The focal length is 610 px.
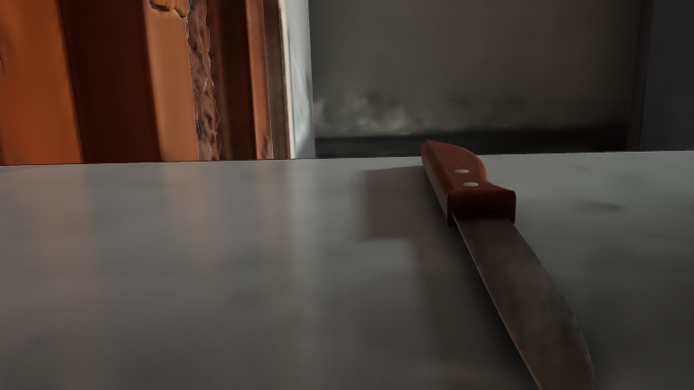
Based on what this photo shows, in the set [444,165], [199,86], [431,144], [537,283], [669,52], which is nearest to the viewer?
[537,283]

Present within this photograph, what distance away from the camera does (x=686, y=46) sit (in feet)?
4.470

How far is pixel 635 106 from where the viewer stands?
1439mm

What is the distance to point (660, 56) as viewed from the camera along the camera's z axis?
4.497 ft

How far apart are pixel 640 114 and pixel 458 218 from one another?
139.6 cm

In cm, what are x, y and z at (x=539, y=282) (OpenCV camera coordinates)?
(4.6, 2.1, 14.6)

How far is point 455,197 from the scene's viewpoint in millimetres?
203

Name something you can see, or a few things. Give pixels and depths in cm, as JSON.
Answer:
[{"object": "brown handled knife", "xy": [450, 166], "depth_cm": 24.1}]

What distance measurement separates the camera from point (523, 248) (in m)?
0.168

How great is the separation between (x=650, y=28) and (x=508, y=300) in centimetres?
143.6

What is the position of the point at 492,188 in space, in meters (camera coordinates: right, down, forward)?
(0.050, -0.002, 0.207)

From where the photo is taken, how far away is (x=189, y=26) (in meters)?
0.861

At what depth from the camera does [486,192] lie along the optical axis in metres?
0.204

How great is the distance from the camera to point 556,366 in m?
0.110

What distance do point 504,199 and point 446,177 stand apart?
0.028 m

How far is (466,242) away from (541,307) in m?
0.044

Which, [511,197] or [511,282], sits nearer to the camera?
[511,282]

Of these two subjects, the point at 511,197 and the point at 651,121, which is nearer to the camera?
the point at 511,197
